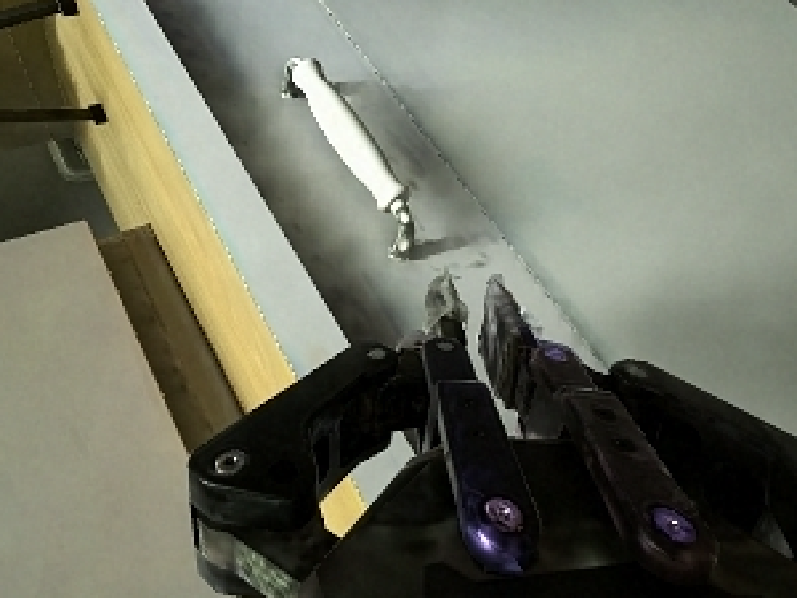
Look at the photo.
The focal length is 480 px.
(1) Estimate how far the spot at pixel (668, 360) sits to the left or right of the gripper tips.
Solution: Right by 134 mm
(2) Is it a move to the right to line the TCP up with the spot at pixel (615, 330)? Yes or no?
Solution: Yes
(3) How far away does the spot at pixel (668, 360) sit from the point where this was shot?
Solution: About 275 mm
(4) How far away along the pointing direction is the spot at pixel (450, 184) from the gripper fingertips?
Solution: About 135 mm
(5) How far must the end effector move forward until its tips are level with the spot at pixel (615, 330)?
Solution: About 85 mm
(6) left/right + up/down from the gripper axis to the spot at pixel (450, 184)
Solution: Right by 10 mm, up by 20 mm
